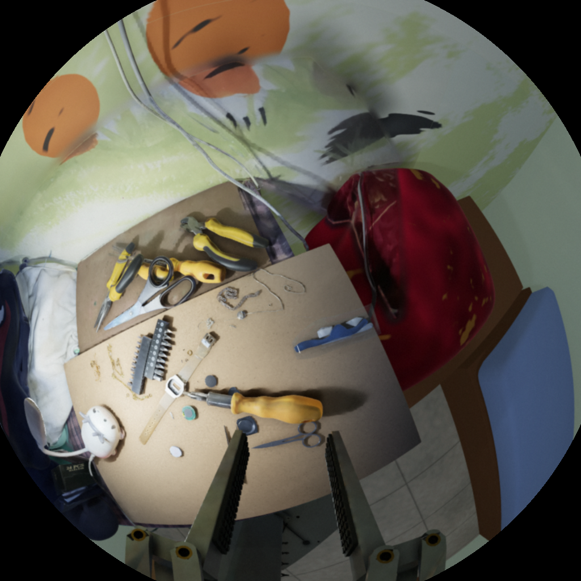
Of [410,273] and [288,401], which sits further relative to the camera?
[410,273]

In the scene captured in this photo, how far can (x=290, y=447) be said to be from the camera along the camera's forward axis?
0.771 feet

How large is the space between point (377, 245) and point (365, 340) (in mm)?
172

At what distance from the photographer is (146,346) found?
10.18 inches

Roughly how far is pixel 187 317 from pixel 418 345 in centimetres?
37.2

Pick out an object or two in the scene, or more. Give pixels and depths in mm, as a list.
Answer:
- watch (182, 381): 250 mm
- labelled black bit strip (160, 339): 262 mm
- yellow screwdriver (312, 409): 222 mm
- yellow side cutters (199, 241): 303 mm
- white animal shaped lamp (107, 430): 195 mm

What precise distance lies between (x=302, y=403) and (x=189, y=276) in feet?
0.732

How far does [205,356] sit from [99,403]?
0.780 ft

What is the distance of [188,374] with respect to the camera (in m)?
0.257

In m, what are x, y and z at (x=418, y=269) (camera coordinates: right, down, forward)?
(0.220, -0.036, 0.334)

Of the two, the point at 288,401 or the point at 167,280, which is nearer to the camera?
the point at 288,401

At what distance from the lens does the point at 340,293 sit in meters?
0.294

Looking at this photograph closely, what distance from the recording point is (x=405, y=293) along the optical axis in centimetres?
33.6

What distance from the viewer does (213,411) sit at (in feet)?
0.812

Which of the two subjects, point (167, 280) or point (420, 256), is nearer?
point (167, 280)

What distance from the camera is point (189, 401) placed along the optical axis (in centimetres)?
24.9

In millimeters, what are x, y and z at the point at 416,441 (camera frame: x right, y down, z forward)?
(184, 221, 232)

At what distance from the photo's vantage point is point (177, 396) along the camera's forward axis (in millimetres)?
244
